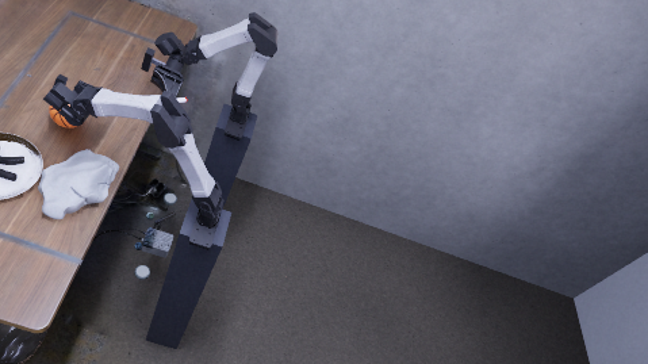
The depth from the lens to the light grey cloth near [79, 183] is 1.5m.
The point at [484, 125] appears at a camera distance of 2.5m.
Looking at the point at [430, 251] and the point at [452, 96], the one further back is the point at [430, 251].
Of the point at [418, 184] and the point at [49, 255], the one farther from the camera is the point at [418, 184].
